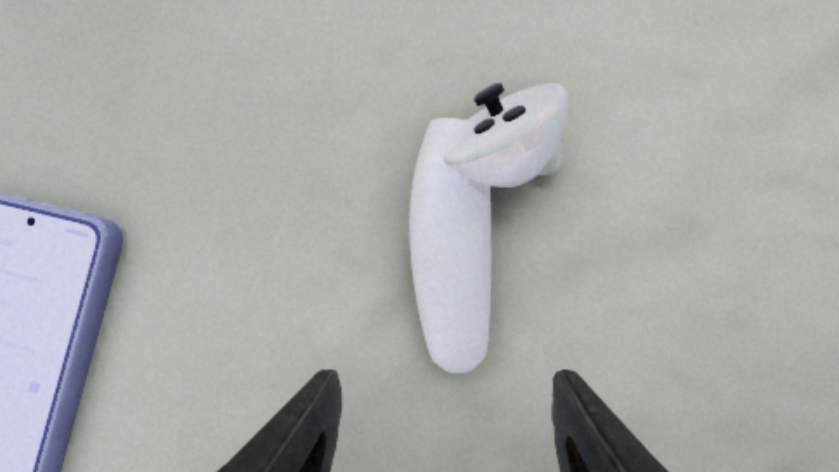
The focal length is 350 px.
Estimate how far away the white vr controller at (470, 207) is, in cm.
14.8
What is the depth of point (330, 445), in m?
0.091
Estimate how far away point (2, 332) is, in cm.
16.9
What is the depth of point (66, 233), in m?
0.170
